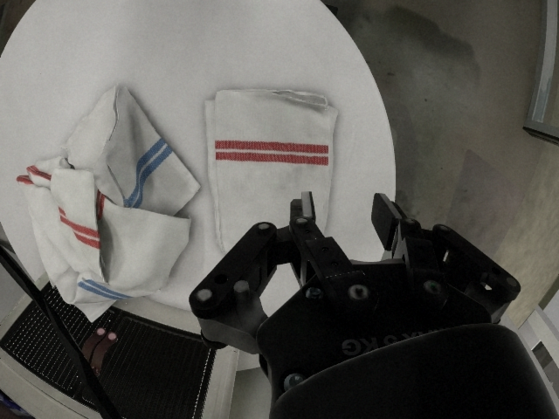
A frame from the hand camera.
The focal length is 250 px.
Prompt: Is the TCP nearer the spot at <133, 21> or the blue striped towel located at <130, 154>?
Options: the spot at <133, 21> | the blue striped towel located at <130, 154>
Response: the blue striped towel located at <130, 154>

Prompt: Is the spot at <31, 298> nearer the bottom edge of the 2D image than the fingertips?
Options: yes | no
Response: yes

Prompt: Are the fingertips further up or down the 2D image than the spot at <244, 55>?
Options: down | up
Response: down

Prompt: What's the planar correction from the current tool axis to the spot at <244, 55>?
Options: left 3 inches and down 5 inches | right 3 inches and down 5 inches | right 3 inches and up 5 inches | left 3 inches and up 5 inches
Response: left 3 inches and up 5 inches

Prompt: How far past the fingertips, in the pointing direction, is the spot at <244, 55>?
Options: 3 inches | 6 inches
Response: 6 inches

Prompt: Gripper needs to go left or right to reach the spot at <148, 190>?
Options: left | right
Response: left

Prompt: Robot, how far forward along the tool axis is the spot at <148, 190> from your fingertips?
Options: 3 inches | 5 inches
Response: 5 inches

